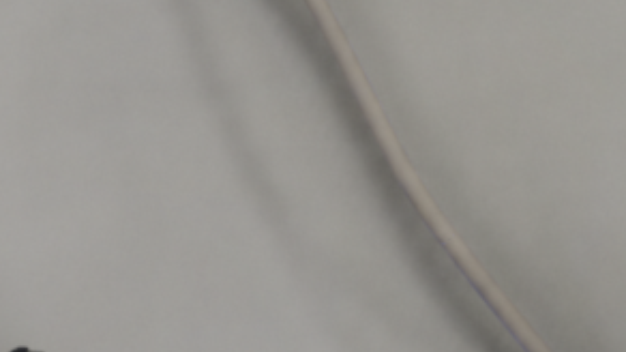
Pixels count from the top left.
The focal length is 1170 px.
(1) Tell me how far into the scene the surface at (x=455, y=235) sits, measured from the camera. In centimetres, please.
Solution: 18.5 centimeters
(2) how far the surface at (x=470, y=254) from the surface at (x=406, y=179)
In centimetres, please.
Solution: 1.6 centimeters
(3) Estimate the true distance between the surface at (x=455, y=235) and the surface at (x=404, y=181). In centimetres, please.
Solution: 1.2 centimeters
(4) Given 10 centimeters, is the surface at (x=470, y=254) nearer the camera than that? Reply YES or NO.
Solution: NO
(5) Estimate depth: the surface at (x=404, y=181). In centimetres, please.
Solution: 18.7 centimeters
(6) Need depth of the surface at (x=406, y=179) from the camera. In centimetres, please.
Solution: 18.7 centimeters
